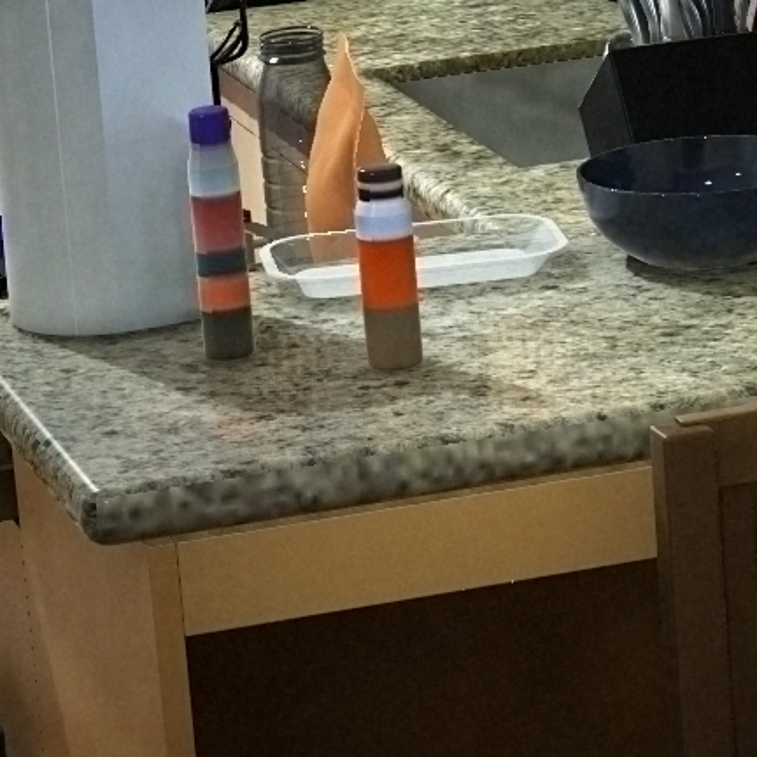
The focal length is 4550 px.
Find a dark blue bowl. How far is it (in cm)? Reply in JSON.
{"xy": [670, 197], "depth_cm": 327.8}
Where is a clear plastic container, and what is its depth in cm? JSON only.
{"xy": [496, 253], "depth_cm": 341.6}
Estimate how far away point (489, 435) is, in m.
2.968
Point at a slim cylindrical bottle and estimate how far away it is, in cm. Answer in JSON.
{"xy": [386, 332], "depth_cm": 310.8}
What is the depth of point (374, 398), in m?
3.056
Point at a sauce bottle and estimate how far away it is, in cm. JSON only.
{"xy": [226, 211], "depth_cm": 313.9}
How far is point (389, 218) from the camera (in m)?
3.087
